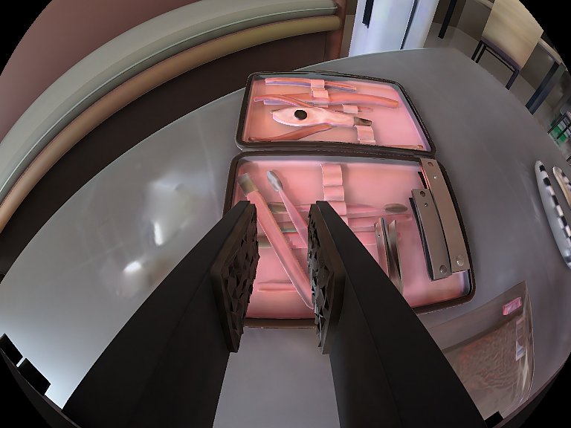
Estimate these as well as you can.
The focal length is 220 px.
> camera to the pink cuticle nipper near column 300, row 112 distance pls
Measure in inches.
Approximately 6 in.
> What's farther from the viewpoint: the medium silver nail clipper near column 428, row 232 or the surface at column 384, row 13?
The surface at column 384, row 13.
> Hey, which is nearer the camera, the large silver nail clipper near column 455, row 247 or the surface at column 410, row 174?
The large silver nail clipper near column 455, row 247.
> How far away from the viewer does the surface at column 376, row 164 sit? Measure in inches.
Approximately 5 in.
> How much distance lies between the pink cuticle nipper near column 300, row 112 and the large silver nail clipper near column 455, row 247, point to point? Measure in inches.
Approximately 5 in.
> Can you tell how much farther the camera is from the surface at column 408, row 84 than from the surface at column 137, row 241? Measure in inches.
Approximately 3 in.
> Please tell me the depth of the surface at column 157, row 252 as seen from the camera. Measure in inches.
Approximately 5 in.
